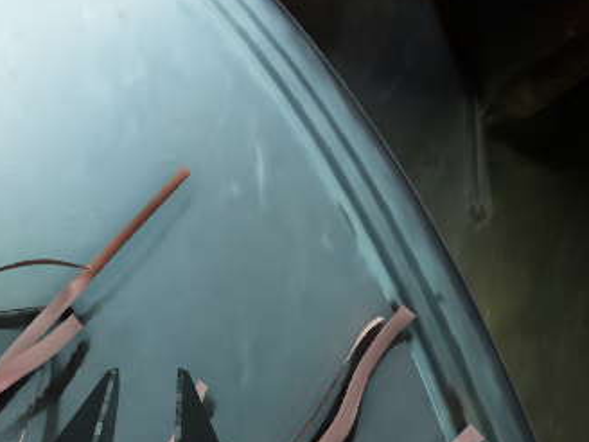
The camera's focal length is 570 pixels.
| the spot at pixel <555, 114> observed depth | 1196 millimeters |
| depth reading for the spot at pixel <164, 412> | 213 millimeters |
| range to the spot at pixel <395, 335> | 231 millimeters |
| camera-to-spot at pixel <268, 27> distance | 244 millimeters |
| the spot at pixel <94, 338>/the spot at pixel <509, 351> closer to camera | the spot at pixel <94, 338> |
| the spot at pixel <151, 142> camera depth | 228 millimeters |
